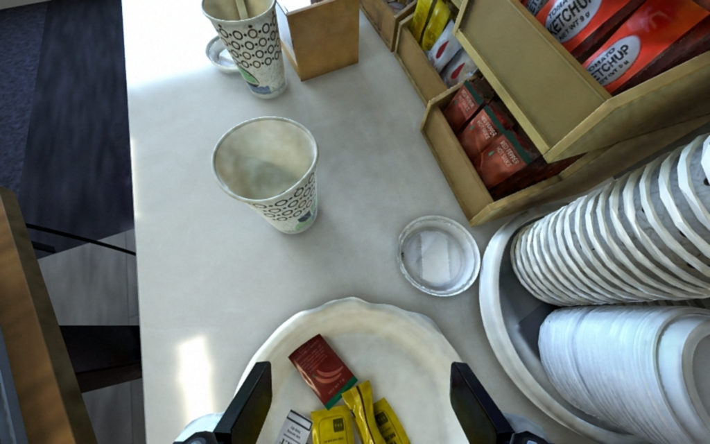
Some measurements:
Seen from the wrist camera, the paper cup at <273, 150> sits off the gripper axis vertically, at fourteen centimetres up.
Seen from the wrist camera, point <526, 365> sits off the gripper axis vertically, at seven centimetres down.
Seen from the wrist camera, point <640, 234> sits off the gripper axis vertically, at seven centimetres up.
